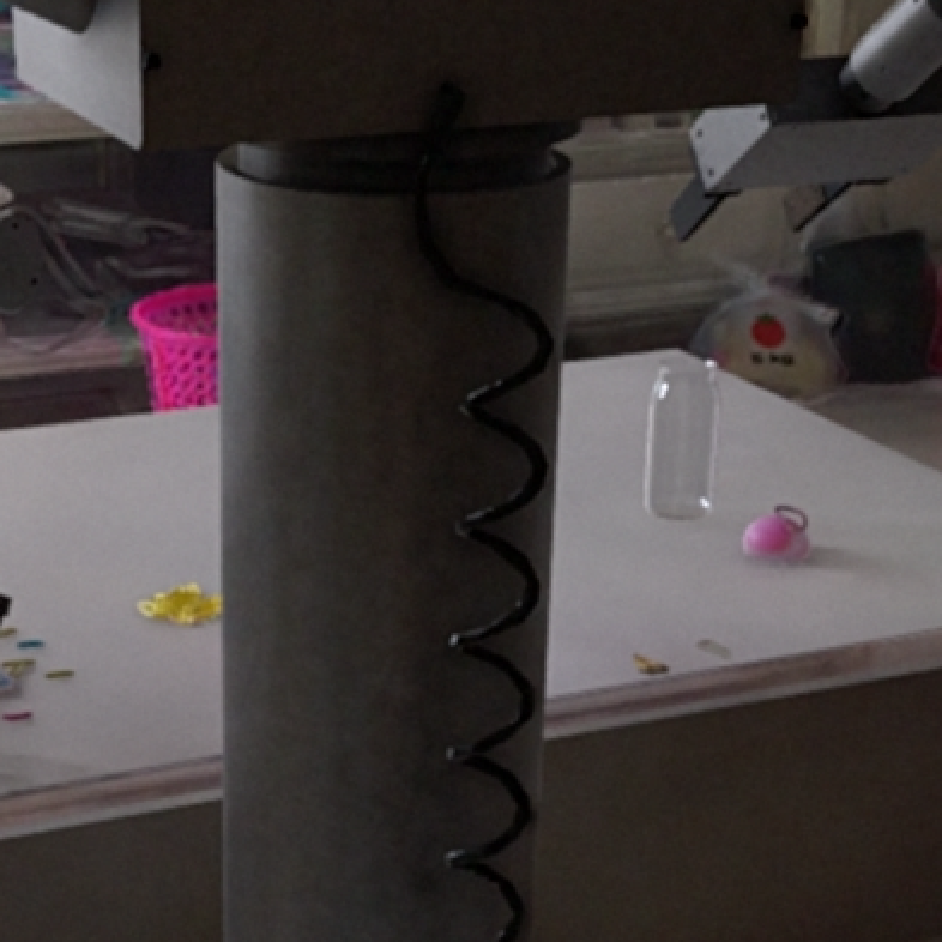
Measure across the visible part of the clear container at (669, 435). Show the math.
True size ≈ 12.4 cm
Opposite edges: (676, 519), (689, 357)
Size in the image = sqrt((689 - 676)^2 + (519 - 357)^2) = 163 px
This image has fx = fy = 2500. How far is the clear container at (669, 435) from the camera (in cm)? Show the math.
Distance = focal length * true size / size in the image = 2500 * 12.4 / 163 = 190.2 cm
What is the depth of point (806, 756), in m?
1.770
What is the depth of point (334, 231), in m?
1.044
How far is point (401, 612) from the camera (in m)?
1.112
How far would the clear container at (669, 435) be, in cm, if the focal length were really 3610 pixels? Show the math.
Distance = focal length * true size / size in the image = 3610 * 12.4 / 163 = 274.6 cm
